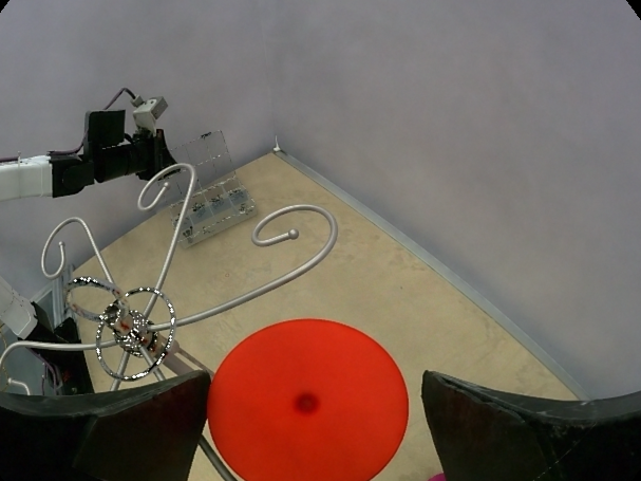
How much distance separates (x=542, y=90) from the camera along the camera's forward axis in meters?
0.221

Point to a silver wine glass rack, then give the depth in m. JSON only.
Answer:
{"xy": [134, 333], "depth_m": 0.108}

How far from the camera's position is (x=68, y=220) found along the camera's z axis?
0.475 feet

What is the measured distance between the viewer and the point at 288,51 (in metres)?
0.543

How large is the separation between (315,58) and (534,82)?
0.440m

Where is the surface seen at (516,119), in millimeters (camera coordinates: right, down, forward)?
(266, -164, 275)

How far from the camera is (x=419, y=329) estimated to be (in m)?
0.440

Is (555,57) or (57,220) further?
(57,220)

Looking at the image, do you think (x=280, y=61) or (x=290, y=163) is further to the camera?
(x=290, y=163)

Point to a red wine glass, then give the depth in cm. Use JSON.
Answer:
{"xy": [280, 408], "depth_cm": 8.6}

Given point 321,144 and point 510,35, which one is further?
point 321,144

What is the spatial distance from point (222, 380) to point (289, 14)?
677 mm

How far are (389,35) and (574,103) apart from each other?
0.982ft

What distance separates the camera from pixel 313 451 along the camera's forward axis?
7.2 cm

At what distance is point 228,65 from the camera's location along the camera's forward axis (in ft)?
1.871

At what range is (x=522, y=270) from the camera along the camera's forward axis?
0.382 metres

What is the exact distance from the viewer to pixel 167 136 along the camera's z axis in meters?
0.579

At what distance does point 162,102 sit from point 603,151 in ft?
2.218

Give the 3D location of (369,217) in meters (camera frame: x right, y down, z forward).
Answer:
(0.116, -0.055, 0.637)
